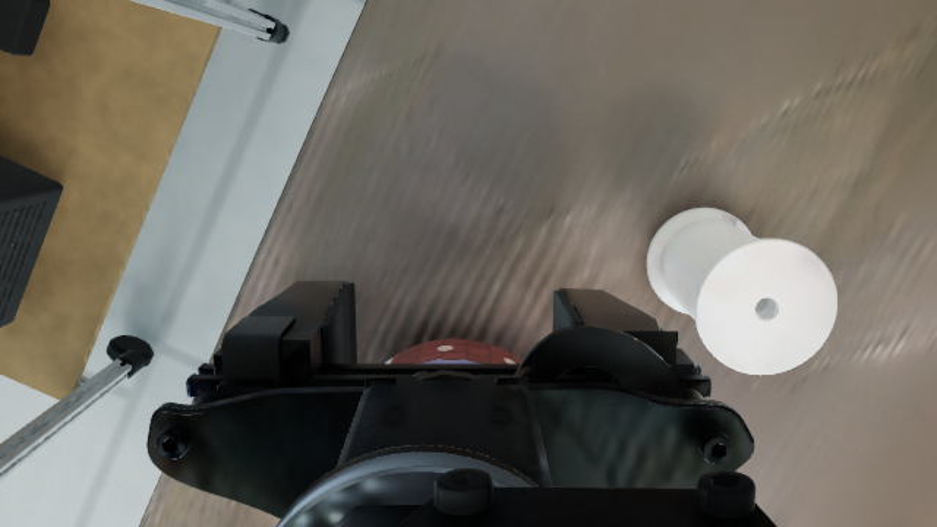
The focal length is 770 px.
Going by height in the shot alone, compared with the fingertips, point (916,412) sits lower.
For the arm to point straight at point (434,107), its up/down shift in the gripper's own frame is 5.4cm up.
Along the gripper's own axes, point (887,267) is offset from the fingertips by 12.1cm right, 1.0cm up and 2.3cm forward.
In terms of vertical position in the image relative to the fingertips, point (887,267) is further up.
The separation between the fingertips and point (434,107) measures 5.9cm.
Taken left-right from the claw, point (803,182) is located 9.5cm right.
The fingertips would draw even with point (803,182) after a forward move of 2.3cm.
